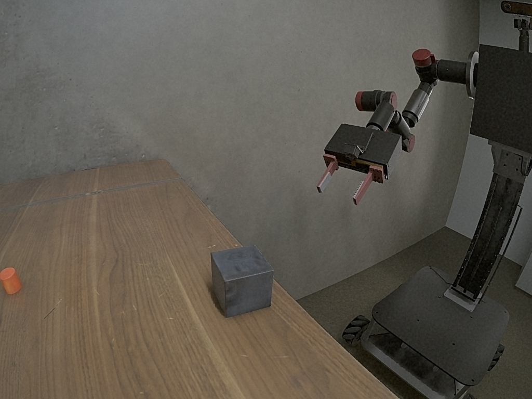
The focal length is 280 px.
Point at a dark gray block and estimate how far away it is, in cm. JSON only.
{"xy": [250, 279], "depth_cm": 26.2}
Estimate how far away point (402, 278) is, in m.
1.669
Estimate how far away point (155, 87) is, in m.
0.741
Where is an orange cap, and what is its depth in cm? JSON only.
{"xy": [7, 279], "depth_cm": 22.9}
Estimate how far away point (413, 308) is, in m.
0.989
